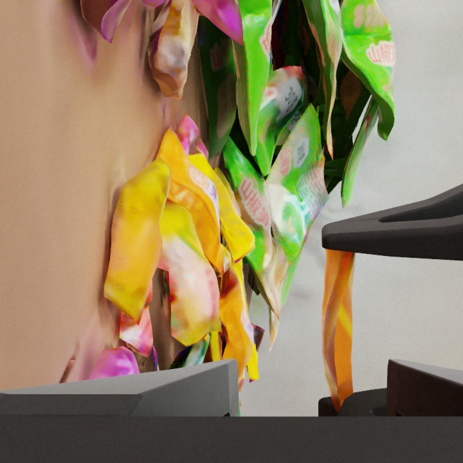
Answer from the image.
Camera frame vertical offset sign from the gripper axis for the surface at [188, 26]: up
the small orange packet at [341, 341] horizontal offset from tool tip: 0.3 inches right
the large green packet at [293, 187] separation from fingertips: 15.7 inches
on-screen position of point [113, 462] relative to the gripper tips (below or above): below
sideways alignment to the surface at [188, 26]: 2.1 inches left
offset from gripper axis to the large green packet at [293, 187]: 0.5 inches left and 1.0 inches down
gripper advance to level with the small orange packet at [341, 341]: 0.7 inches
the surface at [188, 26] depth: 11.7 inches
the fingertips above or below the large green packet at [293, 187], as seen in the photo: below
